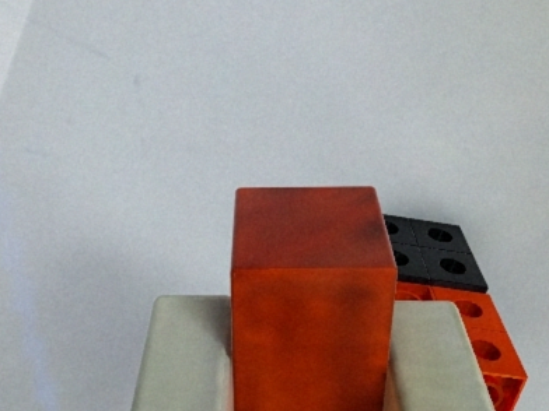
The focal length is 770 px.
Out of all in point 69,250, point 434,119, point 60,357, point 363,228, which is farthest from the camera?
point 60,357

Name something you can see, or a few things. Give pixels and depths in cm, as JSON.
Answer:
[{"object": "smooth red block", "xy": [292, 311], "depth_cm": 13.3}]

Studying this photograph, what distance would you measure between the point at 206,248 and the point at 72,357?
74 mm

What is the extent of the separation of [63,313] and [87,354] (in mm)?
21

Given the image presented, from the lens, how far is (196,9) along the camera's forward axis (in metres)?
0.235

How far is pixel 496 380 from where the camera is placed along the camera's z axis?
0.214 metres

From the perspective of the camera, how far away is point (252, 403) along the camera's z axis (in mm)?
143

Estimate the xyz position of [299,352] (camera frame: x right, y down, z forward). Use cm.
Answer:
(0.4, 2.6, 13.7)

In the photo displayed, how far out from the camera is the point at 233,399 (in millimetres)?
144

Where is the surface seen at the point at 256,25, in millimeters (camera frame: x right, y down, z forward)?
(-5, -56, 238)

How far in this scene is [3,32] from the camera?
0.776 ft

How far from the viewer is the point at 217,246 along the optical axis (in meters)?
0.277

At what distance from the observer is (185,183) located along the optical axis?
0.265 m

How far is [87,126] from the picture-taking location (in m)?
0.253

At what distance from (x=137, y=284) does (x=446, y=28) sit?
0.464 ft

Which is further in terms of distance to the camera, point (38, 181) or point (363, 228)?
point (38, 181)

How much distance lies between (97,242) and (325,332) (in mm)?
158

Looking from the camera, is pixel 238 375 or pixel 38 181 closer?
pixel 238 375
